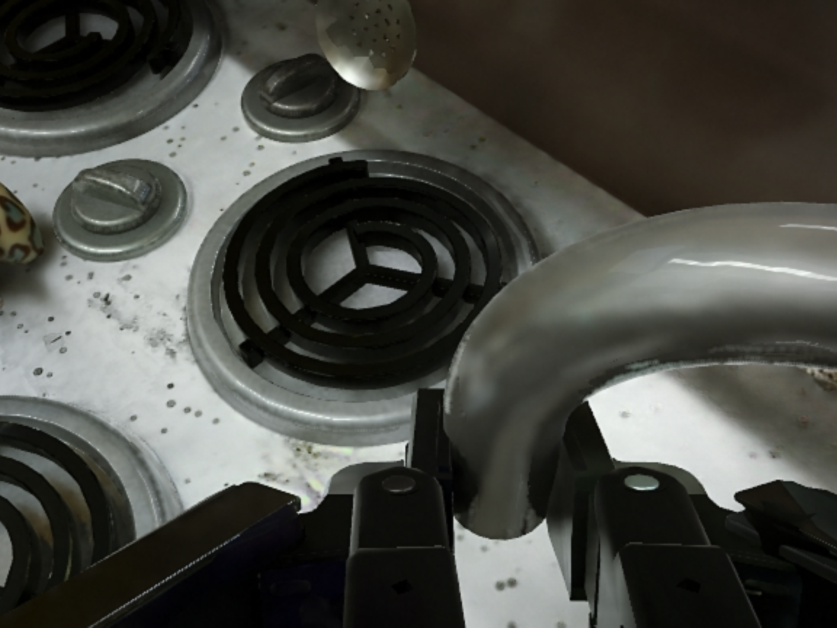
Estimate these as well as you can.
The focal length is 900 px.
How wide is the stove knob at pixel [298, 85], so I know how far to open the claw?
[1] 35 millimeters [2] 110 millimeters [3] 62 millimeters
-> 1
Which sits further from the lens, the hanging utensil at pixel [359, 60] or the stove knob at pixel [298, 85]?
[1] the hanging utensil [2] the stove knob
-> 2
